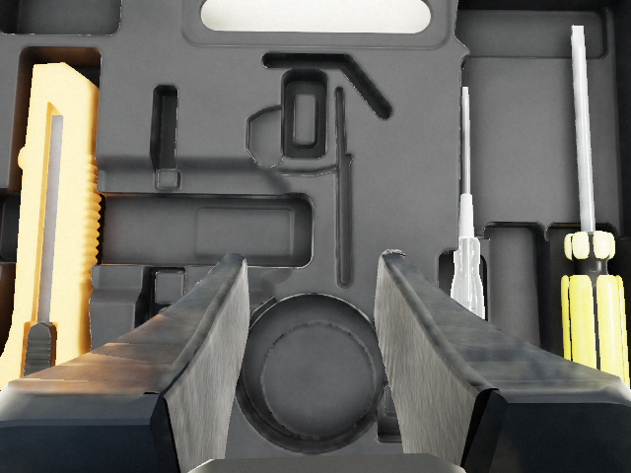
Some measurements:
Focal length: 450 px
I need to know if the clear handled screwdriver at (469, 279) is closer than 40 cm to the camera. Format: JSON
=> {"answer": true}
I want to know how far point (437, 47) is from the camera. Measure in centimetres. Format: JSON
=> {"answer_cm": 18.2}
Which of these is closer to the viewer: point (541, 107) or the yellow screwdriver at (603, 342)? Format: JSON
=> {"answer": "yellow screwdriver at (603, 342)"}
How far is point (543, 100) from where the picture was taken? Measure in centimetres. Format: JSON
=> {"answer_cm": 19.7}
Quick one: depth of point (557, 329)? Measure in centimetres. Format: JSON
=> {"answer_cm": 19.3}
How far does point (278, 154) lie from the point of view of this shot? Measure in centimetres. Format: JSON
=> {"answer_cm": 18.1}
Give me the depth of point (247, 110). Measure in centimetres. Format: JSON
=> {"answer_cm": 18.0}
